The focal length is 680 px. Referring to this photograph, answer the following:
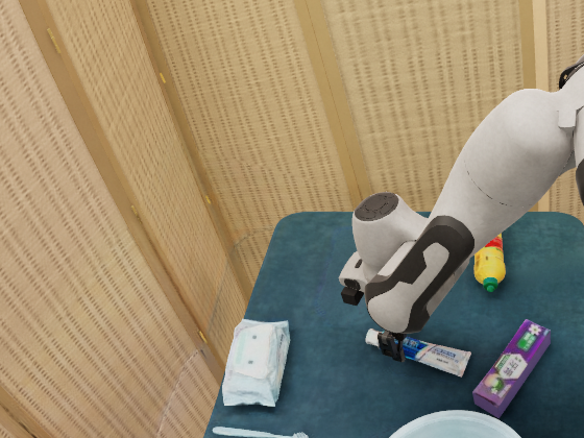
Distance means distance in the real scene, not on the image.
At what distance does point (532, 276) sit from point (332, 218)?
483 millimetres

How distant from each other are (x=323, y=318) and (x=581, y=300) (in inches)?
20.00

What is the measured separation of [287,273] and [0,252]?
1.999ft

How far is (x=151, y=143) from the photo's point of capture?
168.2 cm

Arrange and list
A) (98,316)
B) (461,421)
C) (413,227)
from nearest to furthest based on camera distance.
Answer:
(413,227) → (461,421) → (98,316)

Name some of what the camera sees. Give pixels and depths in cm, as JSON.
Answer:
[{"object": "purple toothpaste box", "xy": [527, 340], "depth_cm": 114.6}, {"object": "wet wipes pack", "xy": [272, 340], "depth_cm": 127.5}]

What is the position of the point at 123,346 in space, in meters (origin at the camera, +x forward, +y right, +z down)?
(1.636, -0.418, 0.314)

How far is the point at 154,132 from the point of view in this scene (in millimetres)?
1716

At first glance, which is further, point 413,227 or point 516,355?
point 516,355

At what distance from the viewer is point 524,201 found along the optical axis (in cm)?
73.0

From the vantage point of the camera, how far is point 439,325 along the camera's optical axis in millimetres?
1270

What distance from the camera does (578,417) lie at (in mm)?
1049

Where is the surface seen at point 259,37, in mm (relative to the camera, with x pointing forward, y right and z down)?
(1659, -86, -451)

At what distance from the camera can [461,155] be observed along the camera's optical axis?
769 mm

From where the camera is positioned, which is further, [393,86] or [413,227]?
[393,86]

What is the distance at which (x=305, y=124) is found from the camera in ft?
6.003

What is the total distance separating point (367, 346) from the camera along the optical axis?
1.279 m

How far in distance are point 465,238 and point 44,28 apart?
0.878m
